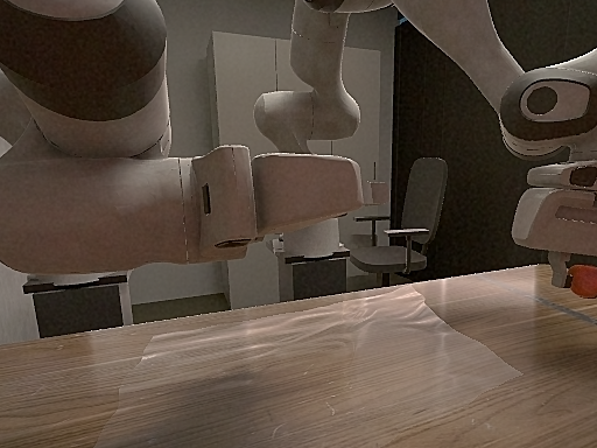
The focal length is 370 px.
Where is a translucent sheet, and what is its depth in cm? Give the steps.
Location: (321, 406)
Edges: (105, 425), (489, 349)
Size in the image = √((489 − 105)² + (425 − 349)²) = 391 px
Physical size ≈ 42.7 cm
Depth = focal length × physical size ÷ size in the image = 370 × 42.7 ÷ 391 = 40.4 cm
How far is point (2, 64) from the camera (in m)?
0.21
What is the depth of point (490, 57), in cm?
57.0
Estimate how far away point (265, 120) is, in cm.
83.7
